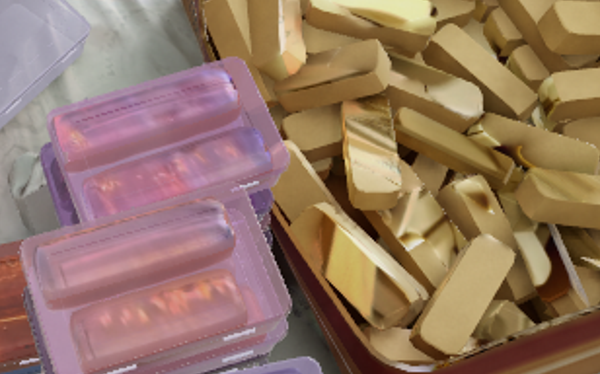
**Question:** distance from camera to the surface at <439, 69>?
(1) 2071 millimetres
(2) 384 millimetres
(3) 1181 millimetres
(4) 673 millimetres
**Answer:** (3) 1181 millimetres

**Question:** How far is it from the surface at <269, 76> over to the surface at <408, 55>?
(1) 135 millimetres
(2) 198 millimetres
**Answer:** (1) 135 millimetres

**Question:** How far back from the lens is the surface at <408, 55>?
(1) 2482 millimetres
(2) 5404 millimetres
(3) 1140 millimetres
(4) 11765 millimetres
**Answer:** (3) 1140 millimetres

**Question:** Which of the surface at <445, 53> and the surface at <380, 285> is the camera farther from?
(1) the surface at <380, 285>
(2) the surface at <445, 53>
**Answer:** (2) the surface at <445, 53>

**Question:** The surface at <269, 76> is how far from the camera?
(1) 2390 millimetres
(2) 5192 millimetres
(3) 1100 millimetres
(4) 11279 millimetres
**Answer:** (3) 1100 millimetres

